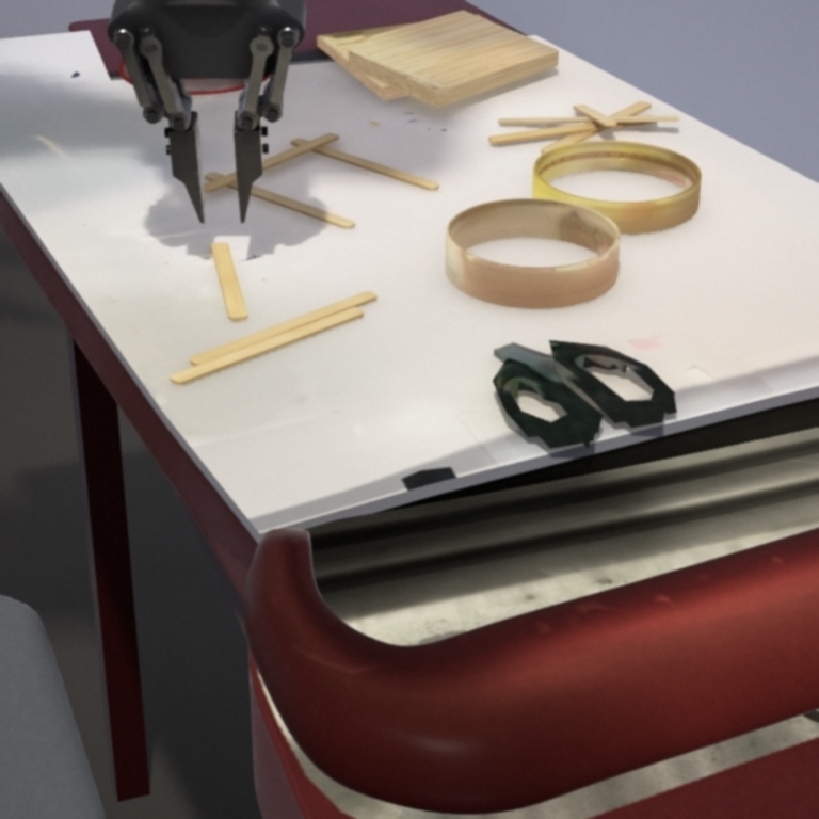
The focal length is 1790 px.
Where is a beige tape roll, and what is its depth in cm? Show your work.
Location: (534, 222)
Edges: (445, 251), (619, 256)
Span in the image = √((619 − 445)² + (256 − 251)²) = 174 px
Real span ≈ 8.9 cm
Depth = focal length × real span / span in the image = 1790 × 8.9 / 174 = 91.6 cm
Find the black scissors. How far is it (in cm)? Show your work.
Location: (572, 360)
Edges: (498, 394), (675, 394)
Span in the image = 675 − 498 = 177 px
Real span ≈ 8.0 cm
Depth = focal length × real span / span in the image = 1790 × 8.0 / 177 = 80.9 cm
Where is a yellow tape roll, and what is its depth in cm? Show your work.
Location: (605, 155)
Edges: (532, 179), (699, 194)
Span in the image = √((699 − 532)² + (194 − 179)²) = 168 px
Real span ≈ 9.3 cm
Depth = focal length × real span / span in the image = 1790 × 9.3 / 168 = 99.1 cm
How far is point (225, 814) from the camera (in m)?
1.594
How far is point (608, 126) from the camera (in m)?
1.113
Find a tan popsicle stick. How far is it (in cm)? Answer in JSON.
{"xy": [535, 134], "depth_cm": 110.0}
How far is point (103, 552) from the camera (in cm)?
147.6
